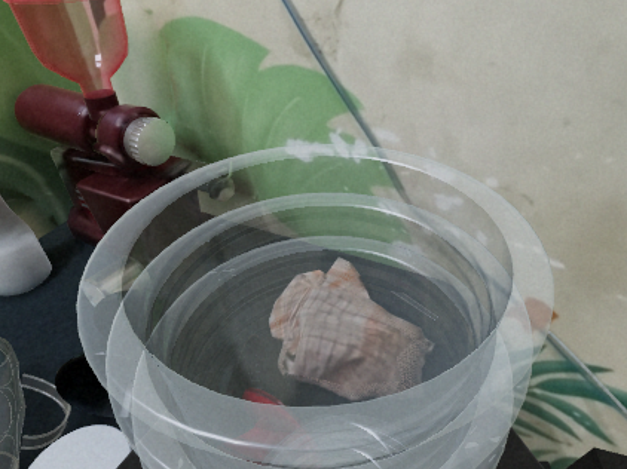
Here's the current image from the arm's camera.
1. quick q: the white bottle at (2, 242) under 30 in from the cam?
Yes
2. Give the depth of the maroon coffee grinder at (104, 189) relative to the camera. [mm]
509 mm
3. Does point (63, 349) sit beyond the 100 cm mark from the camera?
No
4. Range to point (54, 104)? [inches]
20.6 in
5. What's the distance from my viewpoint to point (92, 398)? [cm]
42.5 cm
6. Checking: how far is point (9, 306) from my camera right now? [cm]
55.0 cm
